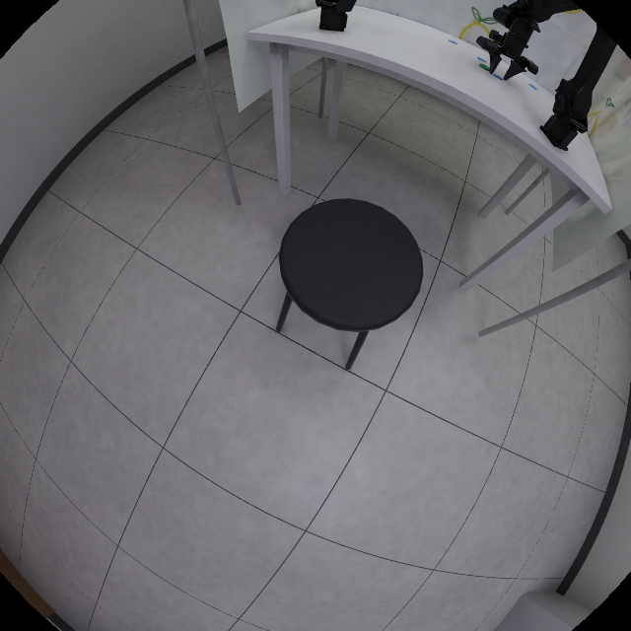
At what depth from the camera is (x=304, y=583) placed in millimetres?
722

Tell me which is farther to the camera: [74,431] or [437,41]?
[74,431]

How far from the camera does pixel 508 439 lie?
2.982 ft

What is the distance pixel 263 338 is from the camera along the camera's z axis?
98.0 cm

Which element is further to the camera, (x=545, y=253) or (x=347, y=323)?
(x=545, y=253)

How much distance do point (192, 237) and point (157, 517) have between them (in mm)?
1160

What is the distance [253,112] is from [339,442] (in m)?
1.756

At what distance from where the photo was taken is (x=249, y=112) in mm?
1333

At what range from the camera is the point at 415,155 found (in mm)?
1289

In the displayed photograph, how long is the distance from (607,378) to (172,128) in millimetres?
3079

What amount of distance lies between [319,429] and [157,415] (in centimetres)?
60.2

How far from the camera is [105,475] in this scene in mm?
783

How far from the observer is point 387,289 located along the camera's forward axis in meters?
0.556

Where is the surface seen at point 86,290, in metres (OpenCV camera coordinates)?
(-1.062, -0.116, 0.989)

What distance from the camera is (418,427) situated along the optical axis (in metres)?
0.918

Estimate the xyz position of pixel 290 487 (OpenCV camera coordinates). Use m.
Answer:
(-0.087, 0.595, 0.841)

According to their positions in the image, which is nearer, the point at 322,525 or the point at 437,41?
the point at 437,41
